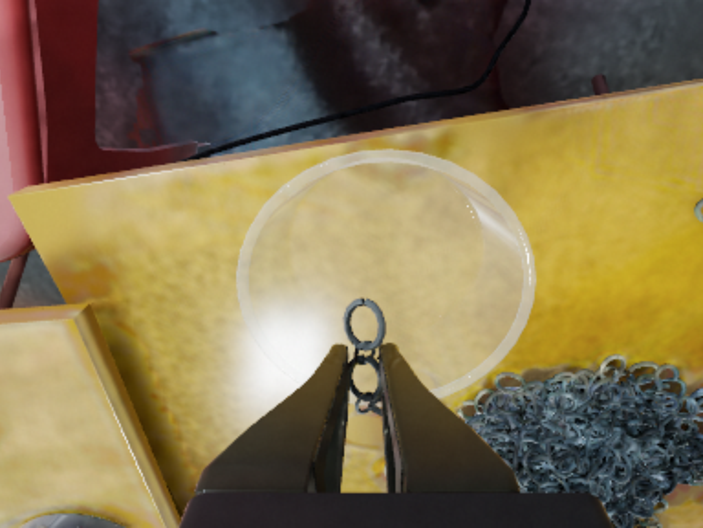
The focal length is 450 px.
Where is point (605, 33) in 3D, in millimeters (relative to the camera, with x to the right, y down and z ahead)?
(345, -312, 594)

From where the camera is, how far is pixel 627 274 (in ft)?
0.70

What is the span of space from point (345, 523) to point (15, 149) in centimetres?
36.8

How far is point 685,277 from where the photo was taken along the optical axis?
0.21 metres

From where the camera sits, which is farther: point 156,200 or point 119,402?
point 119,402

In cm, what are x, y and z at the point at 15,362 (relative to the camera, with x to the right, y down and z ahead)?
(-16.0, 4.7, 22.3)

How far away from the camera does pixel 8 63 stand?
0.30 meters

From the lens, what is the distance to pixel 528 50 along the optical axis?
2.003 feet

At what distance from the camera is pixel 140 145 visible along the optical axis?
714mm

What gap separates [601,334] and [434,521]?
0.20m

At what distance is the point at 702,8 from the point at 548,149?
0.61 meters

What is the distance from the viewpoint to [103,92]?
68.0cm

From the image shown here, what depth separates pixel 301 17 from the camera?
2.014 feet

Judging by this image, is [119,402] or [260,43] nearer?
[119,402]

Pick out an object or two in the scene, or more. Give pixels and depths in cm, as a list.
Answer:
- linked grey metal rings (376, 398): 15.5 cm

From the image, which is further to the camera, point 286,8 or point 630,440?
point 286,8

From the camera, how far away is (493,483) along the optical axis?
0.07 metres

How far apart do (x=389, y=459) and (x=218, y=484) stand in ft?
0.21
